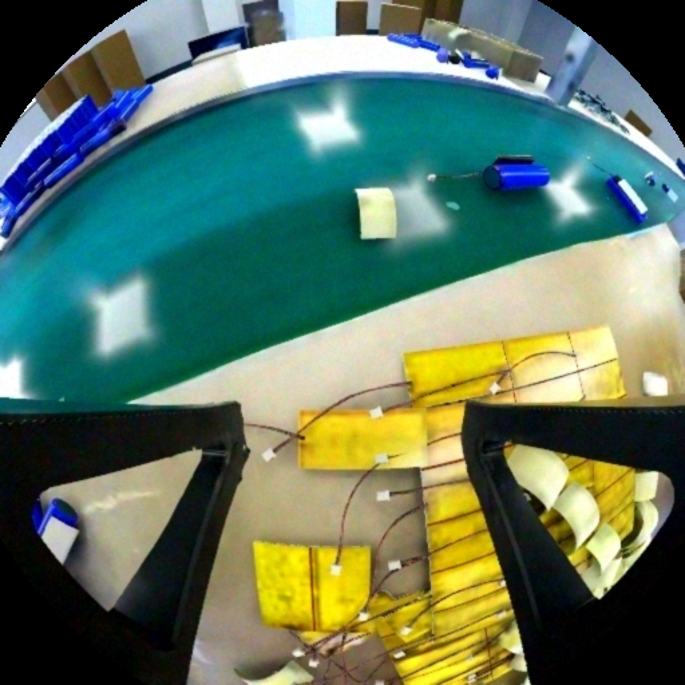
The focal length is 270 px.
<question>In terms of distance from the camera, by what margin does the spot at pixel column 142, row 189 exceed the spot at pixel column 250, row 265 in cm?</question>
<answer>2.4 cm</answer>
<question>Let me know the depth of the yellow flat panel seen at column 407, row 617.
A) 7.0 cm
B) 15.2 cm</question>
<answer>A)</answer>
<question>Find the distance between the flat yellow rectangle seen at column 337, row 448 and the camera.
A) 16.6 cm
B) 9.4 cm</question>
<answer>B)</answer>
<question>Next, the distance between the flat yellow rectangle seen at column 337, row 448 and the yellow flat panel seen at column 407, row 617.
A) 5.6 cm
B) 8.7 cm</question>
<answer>B)</answer>
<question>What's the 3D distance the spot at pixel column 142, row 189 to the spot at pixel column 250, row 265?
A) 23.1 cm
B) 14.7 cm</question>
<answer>B)</answer>
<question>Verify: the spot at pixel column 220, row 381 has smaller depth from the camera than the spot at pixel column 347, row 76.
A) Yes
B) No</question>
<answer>A)</answer>
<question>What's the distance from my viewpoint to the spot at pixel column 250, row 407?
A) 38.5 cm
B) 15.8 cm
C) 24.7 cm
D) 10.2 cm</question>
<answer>D)</answer>
